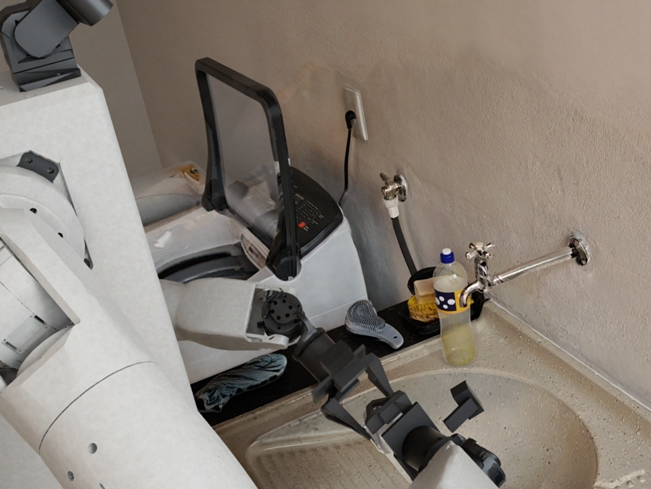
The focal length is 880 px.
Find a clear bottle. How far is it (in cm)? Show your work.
Pixel: (456, 278)
Endpoints: (438, 315), (469, 311)
Apparent size = √((469 - 438)² + (315 - 311)²) = 31 px
Actual size ≈ 5.5 cm
Distance = focal length · actual size / apparent size = 880 · 5.5 / 31 = 156.1 cm
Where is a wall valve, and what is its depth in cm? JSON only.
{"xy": [392, 187], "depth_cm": 187.9}
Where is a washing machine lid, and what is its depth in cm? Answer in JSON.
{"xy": [246, 154], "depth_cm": 211.5}
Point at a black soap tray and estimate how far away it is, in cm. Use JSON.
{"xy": [426, 328], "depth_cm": 167.5}
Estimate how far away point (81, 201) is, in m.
0.870
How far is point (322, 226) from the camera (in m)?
1.976
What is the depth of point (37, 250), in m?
0.695
